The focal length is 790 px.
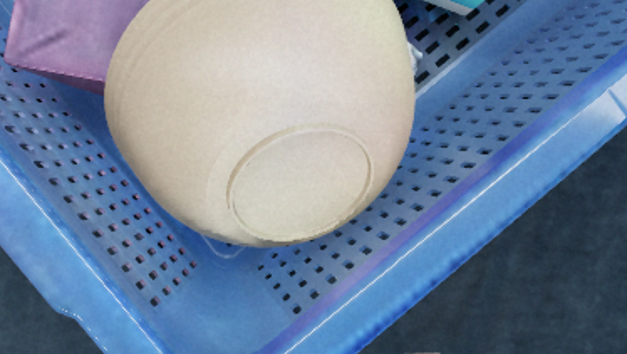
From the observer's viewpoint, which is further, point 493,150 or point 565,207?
point 565,207

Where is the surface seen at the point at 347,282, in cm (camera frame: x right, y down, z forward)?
(1.1, 3.4, 25.5)

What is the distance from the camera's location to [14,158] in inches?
9.44

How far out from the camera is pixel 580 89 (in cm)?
26.7

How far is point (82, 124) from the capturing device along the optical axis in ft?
1.085

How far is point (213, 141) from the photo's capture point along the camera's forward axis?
0.249 m

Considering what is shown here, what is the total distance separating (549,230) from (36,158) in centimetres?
23.0

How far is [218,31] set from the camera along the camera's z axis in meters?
0.248

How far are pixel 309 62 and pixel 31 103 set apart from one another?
113mm

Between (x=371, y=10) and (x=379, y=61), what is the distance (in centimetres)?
1.9

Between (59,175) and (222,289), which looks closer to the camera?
(59,175)

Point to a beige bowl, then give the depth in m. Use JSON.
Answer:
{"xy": [312, 89], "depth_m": 0.248}

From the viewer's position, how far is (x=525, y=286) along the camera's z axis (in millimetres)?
365

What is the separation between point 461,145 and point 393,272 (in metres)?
0.068

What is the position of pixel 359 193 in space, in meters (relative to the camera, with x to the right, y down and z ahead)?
(0.016, 0.006, 0.279)

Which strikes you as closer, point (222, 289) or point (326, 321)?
point (326, 321)

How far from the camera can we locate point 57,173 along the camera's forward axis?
265mm

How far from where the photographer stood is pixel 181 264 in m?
0.313
